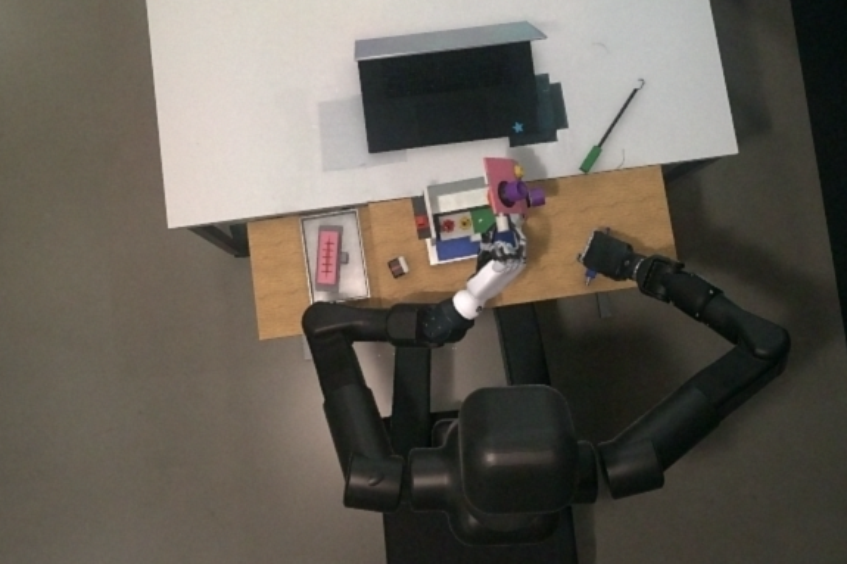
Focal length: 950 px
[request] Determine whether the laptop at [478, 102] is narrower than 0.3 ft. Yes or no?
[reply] No.
